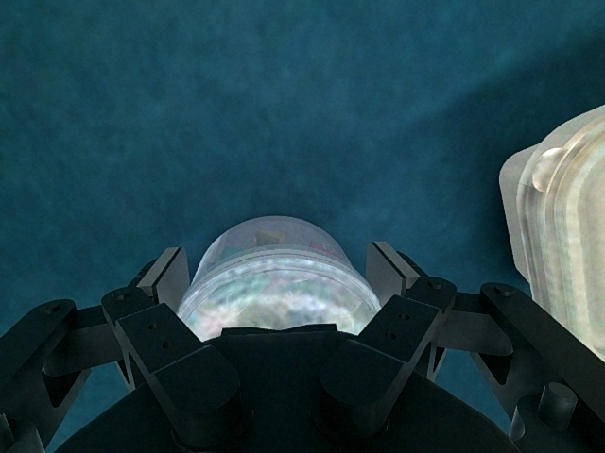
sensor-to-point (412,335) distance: 7 centimeters
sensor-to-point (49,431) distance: 8 centimeters
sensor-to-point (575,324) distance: 15 centimeters
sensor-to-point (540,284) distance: 16 centimeters
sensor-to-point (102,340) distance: 9 centimeters
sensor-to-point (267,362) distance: 7 centimeters
